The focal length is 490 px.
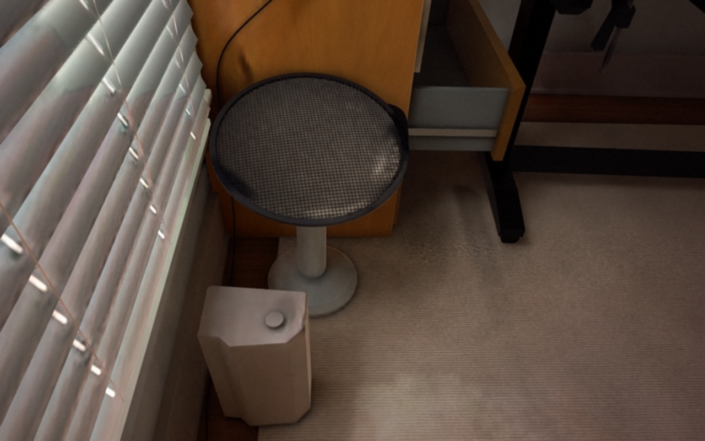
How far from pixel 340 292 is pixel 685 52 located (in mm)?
1743

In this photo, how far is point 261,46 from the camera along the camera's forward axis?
981mm

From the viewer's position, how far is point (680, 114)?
193.1 cm

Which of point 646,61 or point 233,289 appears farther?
point 646,61

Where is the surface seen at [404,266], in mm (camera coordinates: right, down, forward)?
(140, 124, 1310)

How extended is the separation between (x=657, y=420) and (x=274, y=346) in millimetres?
841

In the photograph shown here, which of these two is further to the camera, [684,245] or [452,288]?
[684,245]

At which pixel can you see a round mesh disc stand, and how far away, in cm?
[307, 182], 98.6 cm

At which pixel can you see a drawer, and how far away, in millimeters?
(425,12), 945 millimeters

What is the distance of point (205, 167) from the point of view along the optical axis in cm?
121.6

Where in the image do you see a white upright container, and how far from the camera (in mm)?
(273, 332), 794 mm

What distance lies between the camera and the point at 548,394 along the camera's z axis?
3.495 feet

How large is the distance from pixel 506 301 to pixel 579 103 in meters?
1.118

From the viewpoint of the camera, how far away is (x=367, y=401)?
3.406 feet

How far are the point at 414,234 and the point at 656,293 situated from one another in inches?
25.56

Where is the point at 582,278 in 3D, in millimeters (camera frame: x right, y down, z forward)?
(615, 155, 1304)

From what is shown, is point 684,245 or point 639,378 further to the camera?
point 684,245

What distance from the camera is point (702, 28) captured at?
6.086ft

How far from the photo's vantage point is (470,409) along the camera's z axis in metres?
1.034

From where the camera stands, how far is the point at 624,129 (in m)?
1.830
